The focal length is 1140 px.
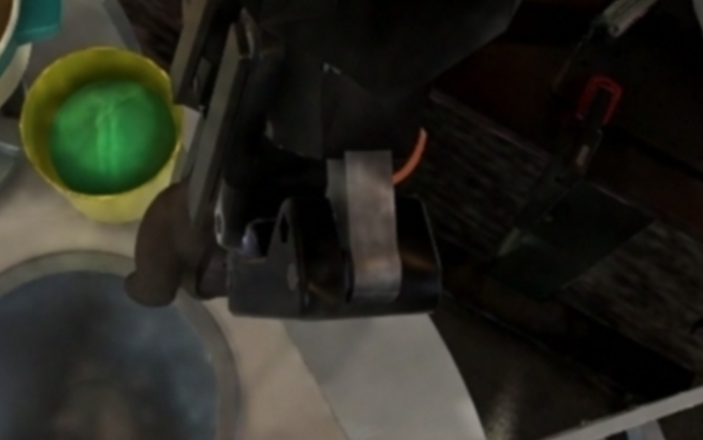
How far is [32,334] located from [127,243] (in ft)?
0.263

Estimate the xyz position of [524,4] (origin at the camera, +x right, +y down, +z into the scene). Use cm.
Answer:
(15.7, -19.7, 104.2)

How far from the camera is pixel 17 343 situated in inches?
24.59

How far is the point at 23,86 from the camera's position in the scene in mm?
611

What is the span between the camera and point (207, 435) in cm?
60.8

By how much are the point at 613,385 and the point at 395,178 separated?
1521 millimetres

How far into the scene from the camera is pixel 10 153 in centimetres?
59.8

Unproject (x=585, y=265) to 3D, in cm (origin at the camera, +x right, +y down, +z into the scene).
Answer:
(30.6, 5.9, 150.4)

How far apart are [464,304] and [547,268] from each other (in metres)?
0.212

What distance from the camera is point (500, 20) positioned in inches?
7.88

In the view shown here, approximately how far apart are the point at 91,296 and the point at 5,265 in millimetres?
52

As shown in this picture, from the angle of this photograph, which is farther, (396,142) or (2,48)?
(2,48)

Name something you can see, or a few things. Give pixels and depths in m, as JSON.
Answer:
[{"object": "sink basin", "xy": [135, 422], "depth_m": 0.643}]

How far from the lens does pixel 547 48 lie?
3.387ft

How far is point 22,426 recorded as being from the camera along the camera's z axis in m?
0.629

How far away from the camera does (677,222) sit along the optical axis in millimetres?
1007

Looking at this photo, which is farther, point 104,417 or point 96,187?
point 104,417

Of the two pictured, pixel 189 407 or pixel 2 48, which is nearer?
pixel 2 48
